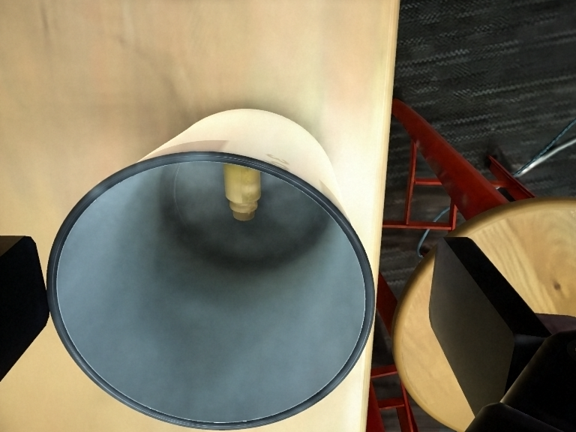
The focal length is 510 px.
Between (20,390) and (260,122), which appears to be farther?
(20,390)

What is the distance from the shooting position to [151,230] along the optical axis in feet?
0.597

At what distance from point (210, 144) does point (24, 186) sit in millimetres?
125

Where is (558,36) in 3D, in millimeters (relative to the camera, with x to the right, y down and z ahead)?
(587, -390, 1098)

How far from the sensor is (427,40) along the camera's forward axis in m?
1.101

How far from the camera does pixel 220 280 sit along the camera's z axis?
19.6 centimetres

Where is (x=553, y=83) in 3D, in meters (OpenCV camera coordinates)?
(0.594, -0.296, 1.133)

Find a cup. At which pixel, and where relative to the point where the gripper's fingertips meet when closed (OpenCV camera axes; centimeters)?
[204, 275], offset (-2.1, 1.6, 7.1)

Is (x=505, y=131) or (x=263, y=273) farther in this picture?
(x=505, y=131)

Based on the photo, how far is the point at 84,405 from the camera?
242mm

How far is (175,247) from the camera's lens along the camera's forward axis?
19.6 cm

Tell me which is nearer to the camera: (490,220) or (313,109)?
(313,109)

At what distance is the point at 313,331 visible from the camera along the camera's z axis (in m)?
0.147

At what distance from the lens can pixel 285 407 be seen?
125 millimetres

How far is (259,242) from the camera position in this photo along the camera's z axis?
0.681 feet

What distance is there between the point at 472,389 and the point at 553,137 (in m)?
1.253

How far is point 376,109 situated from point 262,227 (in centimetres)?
6.4

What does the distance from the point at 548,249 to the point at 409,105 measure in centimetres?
65.5
